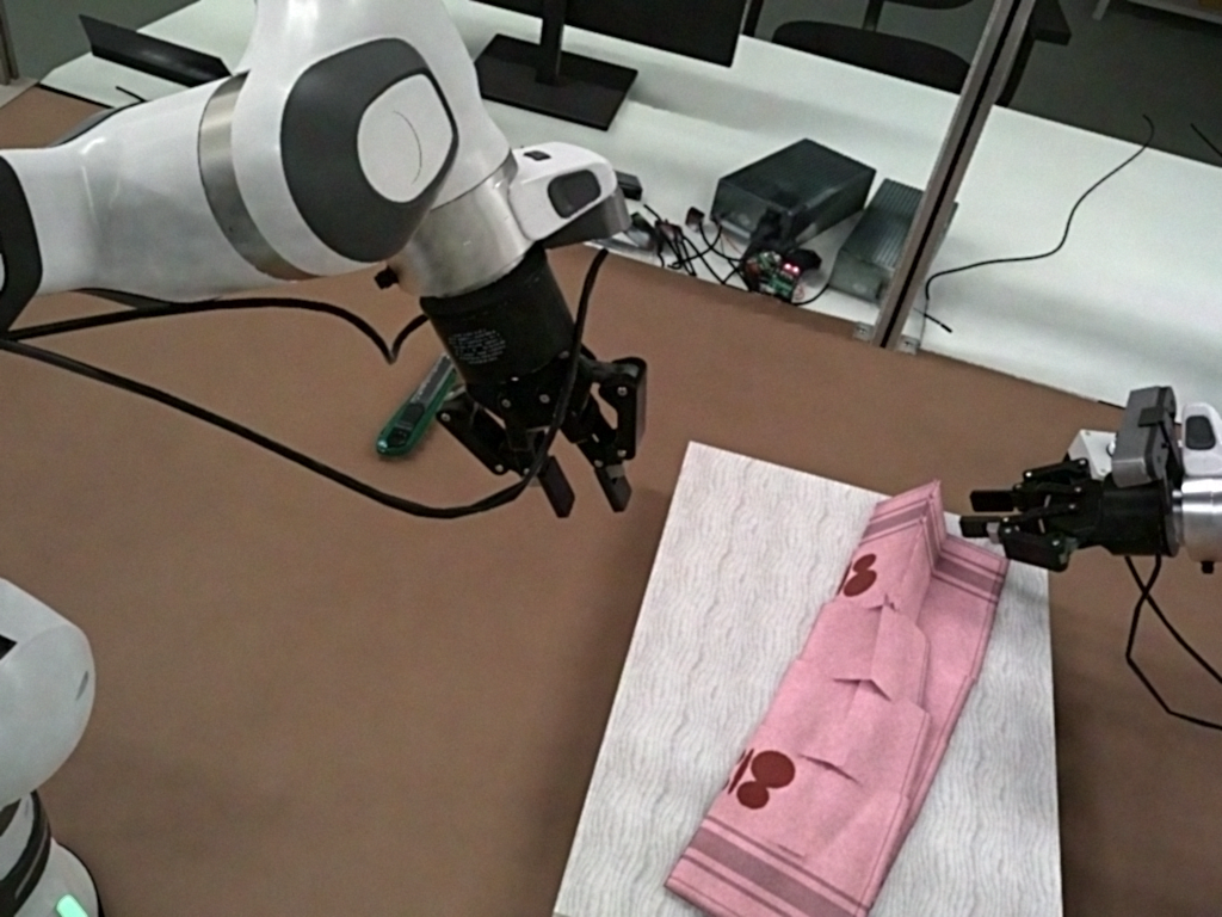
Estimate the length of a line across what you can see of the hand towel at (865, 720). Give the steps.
Physical size ≈ 14.0 cm
Edges: (785, 675), (940, 762)
Size in pixels = √((940 − 785)² + (762 − 675)²) = 178 px
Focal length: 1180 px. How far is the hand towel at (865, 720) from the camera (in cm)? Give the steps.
Depth = focal length × physical size ÷ size in pixels = 1180 × 14.0 ÷ 178 = 92.8 cm
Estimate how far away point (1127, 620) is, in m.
1.193
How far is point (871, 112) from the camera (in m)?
1.919
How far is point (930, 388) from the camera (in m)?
1.412
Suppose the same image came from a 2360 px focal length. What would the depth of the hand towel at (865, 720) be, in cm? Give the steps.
Depth = focal length × physical size ÷ size in pixels = 2360 × 14.0 ÷ 178 = 185.6 cm
